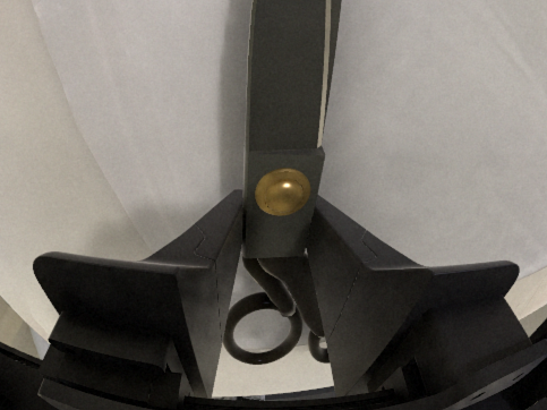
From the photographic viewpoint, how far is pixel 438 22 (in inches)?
3.08

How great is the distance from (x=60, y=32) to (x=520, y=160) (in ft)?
0.761

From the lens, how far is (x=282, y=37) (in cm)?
6.1

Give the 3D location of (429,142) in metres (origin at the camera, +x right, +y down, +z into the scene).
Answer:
(0.069, -0.027, 0.107)

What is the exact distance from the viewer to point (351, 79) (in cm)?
9.2

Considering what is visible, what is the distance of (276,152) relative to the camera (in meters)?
0.080

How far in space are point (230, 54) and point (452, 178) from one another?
0.114 meters

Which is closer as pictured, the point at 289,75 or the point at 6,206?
the point at 289,75

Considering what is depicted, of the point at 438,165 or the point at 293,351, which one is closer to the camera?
the point at 438,165

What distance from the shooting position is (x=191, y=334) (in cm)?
4.5

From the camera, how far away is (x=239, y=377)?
0.239 m

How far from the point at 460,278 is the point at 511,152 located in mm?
126

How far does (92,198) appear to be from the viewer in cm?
11.9

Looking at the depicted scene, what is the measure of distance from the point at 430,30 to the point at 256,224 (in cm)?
10.0

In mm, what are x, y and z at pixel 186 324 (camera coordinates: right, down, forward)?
(-14, 20, 42)

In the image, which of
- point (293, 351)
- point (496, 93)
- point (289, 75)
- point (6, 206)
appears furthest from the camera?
point (293, 351)

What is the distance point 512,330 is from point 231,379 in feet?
0.891

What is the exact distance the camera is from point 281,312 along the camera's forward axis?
13.2 centimetres

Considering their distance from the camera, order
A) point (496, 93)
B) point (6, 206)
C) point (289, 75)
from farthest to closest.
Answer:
point (6, 206) > point (496, 93) > point (289, 75)

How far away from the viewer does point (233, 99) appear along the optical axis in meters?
0.095

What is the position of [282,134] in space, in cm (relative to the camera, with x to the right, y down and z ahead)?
(0.3, -2.0, 7.7)

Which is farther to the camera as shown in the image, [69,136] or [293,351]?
[293,351]

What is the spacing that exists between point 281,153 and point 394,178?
64 mm
